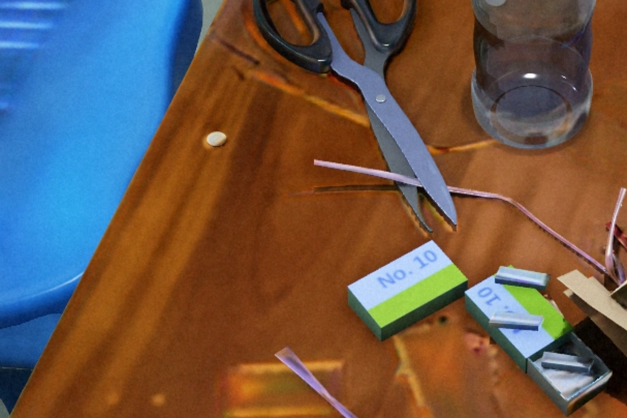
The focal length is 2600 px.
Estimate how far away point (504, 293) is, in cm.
130.1
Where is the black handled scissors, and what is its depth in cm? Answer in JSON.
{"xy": [386, 37], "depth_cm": 142.8}
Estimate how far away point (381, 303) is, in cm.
130.0
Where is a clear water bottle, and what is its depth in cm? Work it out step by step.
Pixel: (513, 68)
Endpoints: (472, 75), (591, 75)
Span in the image = 591 − 472 = 119 px
Real span ≈ 6.3 cm
Depth = focal length × real span / span in the image = 2600 × 6.3 / 119 = 137.6 cm
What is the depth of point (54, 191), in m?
1.858
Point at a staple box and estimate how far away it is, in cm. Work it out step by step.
Pixel: (383, 311)
Endpoints: (359, 317), (454, 264)
Span in the image = √((454 − 359)² + (317 − 264)²) = 109 px
Real span ≈ 5.5 cm
Depth = focal length × real span / span in the image = 2600 × 5.5 / 109 = 131.2 cm
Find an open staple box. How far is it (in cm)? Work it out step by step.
Pixel: (528, 348)
Endpoints: (513, 360), (561, 316)
Span in the image = √((561 − 513)² + (360 − 316)²) = 65 px
Real span ≈ 3.3 cm
Depth = focal length × real span / span in the image = 2600 × 3.3 / 65 = 132.0 cm
